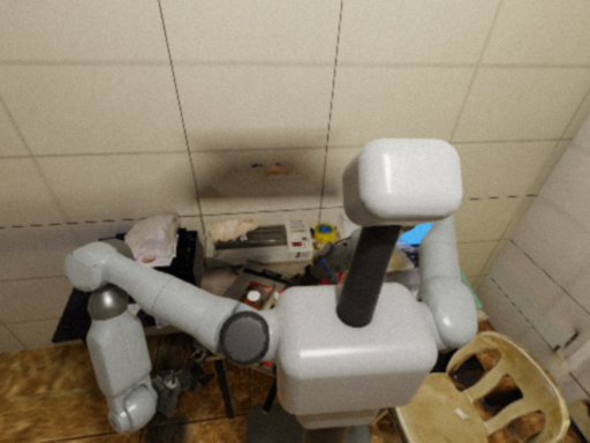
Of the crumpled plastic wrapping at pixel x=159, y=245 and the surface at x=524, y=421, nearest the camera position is the crumpled plastic wrapping at pixel x=159, y=245.
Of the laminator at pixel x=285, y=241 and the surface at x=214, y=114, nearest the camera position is the surface at x=214, y=114.
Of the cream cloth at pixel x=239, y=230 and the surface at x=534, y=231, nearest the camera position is the cream cloth at pixel x=239, y=230.
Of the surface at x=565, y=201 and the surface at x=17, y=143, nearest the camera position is the surface at x=17, y=143.
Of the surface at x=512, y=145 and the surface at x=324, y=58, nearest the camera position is the surface at x=324, y=58.
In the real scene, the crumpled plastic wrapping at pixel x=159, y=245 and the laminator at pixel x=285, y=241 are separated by 0.6 meters, point to point.
